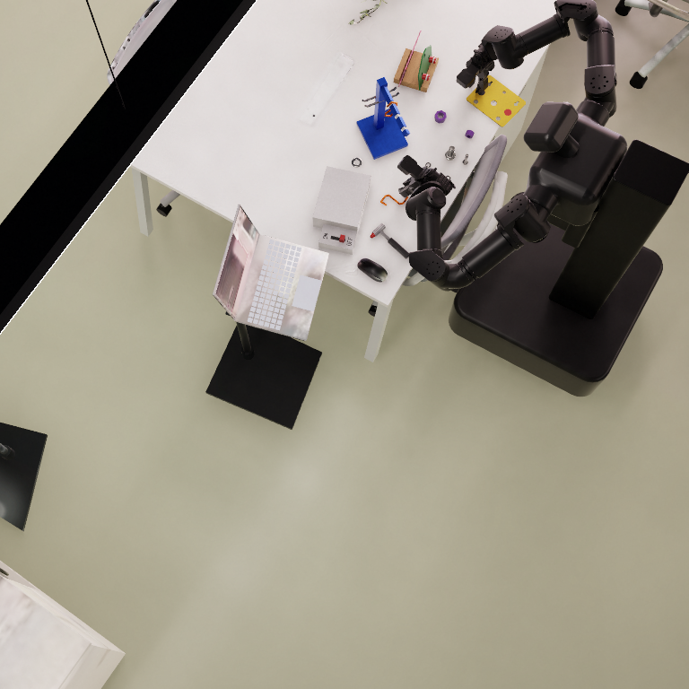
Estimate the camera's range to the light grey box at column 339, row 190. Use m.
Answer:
Approx. 3.91 m
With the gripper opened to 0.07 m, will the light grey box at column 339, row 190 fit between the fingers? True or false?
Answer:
False
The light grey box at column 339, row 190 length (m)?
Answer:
Approx. 0.28 m
